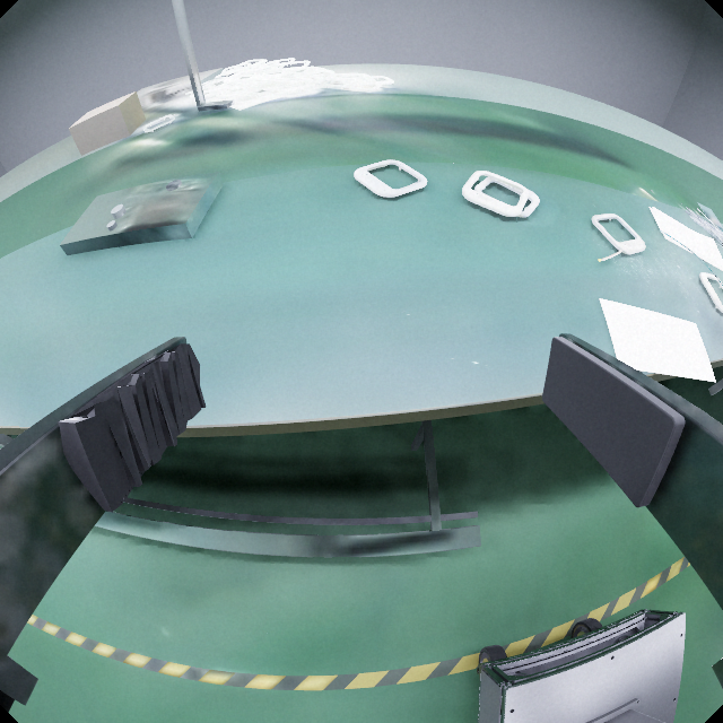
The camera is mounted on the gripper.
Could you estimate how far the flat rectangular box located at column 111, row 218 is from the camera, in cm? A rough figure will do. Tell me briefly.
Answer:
Somewhere near 42 cm.
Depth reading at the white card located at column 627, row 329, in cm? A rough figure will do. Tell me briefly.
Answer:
Somewhere near 34 cm.
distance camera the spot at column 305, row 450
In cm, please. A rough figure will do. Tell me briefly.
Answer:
Close to 106 cm.
